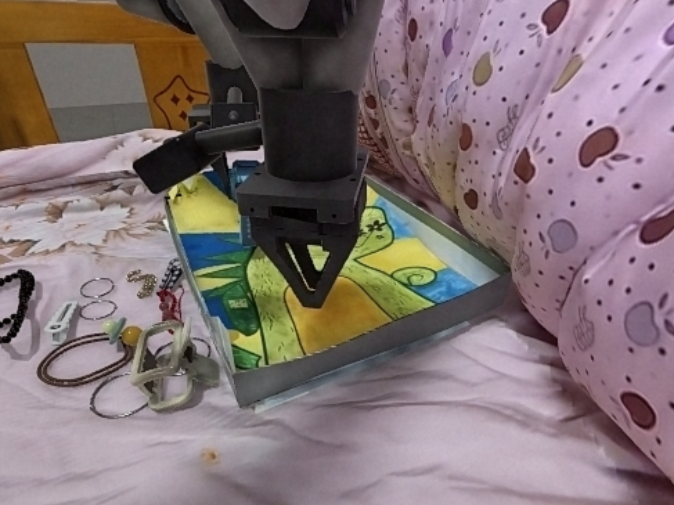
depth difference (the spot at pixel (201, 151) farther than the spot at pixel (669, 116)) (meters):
0.074
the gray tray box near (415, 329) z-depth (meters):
0.309
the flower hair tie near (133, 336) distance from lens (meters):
0.315
